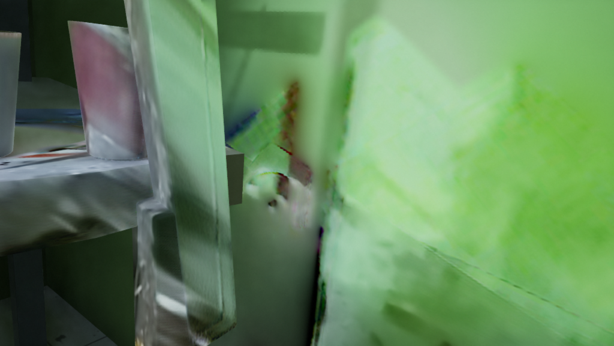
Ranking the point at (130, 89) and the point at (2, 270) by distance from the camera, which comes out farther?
The point at (2, 270).
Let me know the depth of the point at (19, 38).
Roughly 283 millimeters.
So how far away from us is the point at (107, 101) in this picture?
Roughly 294 millimeters.
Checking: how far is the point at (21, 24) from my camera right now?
Roughly 691 millimeters.
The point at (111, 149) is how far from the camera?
Roughly 306 millimeters.
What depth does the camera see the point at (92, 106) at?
Roughly 297 millimeters.
